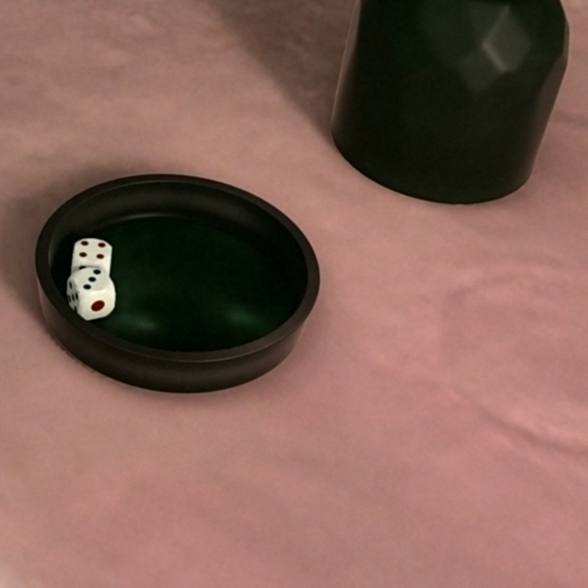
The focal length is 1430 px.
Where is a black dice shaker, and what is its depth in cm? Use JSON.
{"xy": [454, 59], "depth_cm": 44.9}
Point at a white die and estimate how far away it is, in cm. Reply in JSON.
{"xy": [97, 303], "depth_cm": 40.8}
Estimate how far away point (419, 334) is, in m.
0.43
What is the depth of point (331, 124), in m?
0.51
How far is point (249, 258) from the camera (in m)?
0.44
